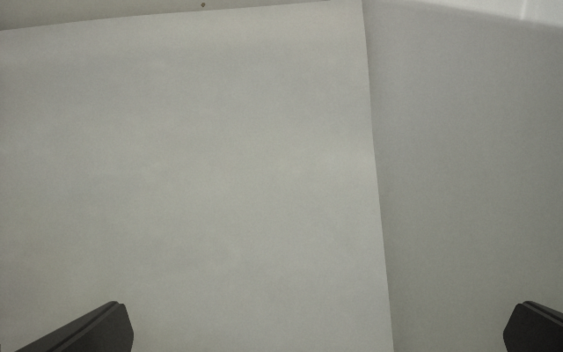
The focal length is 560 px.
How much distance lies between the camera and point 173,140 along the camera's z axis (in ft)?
0.570

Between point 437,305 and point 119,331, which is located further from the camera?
point 437,305

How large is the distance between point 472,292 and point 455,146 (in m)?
0.045

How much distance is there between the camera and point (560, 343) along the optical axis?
90 mm

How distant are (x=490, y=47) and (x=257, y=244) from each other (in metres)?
0.093

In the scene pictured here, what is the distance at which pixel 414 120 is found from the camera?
0.566 ft

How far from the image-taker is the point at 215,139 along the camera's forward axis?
0.173m

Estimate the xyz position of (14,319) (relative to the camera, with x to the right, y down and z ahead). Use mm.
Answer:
(-83, 45, 175)

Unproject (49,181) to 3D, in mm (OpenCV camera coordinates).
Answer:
(-72, 2, 174)

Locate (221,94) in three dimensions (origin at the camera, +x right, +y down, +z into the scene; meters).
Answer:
(-0.018, -0.025, 0.172)

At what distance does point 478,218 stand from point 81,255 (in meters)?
0.123

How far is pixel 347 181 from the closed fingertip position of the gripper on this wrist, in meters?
0.068

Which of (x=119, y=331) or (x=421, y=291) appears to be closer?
(x=119, y=331)

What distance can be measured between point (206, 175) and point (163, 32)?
46mm

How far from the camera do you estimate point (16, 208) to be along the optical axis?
17.4 cm

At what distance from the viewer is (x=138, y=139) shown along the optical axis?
0.570 feet

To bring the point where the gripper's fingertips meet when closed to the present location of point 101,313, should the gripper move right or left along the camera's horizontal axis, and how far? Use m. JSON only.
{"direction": "left", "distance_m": 0.038}

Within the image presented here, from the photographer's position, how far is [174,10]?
17.5 cm

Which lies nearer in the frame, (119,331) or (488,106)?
(119,331)

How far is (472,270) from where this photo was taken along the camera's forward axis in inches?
6.77

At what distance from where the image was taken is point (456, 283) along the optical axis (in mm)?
172

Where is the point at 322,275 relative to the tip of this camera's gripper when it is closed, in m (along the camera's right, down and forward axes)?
(0.005, 0.003, 0.062)
